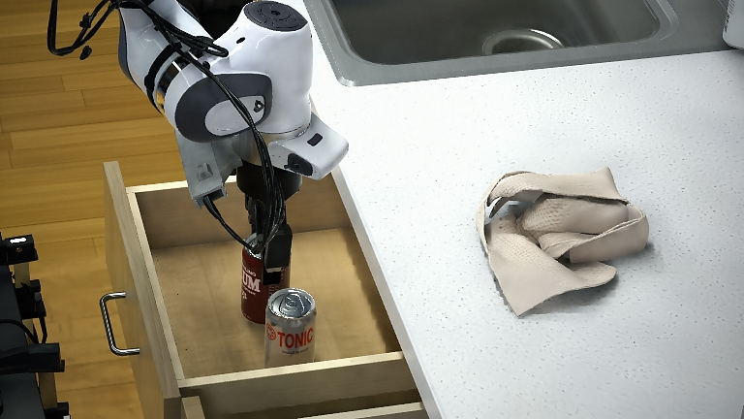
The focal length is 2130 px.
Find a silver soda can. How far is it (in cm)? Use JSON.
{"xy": [288, 313], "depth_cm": 240.4}
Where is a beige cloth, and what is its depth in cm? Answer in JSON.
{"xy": [545, 219], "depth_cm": 240.5}
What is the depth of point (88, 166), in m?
3.929
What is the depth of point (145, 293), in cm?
240.9
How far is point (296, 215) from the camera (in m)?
2.669
